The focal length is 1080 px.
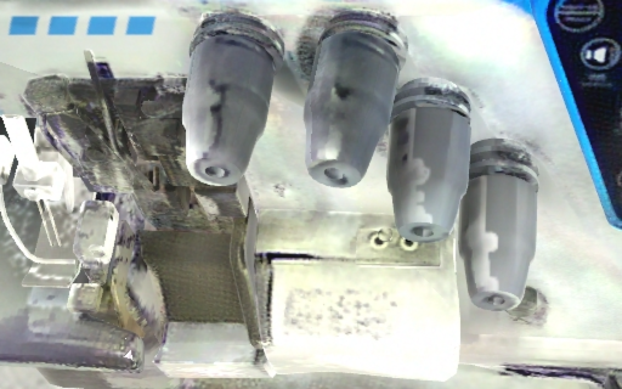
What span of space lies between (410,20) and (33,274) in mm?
167

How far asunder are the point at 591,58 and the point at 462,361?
7.74 inches

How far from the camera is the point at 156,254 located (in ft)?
1.270

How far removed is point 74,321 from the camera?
369 mm

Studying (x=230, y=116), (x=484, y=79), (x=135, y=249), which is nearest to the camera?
(x=230, y=116)

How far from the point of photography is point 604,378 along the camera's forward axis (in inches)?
17.75

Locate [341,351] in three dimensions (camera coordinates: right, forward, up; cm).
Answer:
(1.1, 38.0, -5.5)

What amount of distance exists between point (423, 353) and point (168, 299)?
98 mm

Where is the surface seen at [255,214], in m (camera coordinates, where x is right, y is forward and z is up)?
(-0.019, 0.375, -0.007)

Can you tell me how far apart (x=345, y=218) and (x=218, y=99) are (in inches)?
4.05

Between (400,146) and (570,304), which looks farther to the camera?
(570,304)

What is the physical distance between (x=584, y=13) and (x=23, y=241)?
0.707 feet

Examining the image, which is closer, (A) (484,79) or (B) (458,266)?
(A) (484,79)

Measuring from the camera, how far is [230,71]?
278 mm

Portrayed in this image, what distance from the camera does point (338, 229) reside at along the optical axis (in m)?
0.363

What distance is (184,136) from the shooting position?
0.321 meters

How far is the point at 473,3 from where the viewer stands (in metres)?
0.278

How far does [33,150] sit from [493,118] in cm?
14.8

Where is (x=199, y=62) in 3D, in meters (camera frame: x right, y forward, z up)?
(-0.029, 0.282, 0.035)

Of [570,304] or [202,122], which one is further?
[570,304]

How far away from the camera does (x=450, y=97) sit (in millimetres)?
300

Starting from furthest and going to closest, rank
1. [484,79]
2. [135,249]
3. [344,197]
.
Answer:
[135,249] > [344,197] > [484,79]

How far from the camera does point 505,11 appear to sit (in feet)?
0.921
